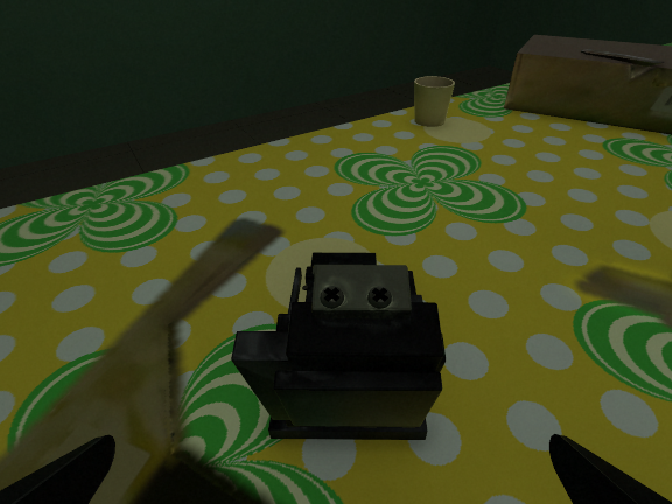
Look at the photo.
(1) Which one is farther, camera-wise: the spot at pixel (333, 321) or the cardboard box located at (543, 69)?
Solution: the cardboard box located at (543, 69)
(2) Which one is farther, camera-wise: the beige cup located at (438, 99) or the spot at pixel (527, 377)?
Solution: the beige cup located at (438, 99)
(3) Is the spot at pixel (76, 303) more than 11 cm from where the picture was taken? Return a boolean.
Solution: true
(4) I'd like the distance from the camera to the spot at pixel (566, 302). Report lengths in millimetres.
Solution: 255 mm
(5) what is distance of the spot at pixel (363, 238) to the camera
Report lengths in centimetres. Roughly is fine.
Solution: 32 cm
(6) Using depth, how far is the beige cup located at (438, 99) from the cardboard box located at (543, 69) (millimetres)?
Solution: 154 mm
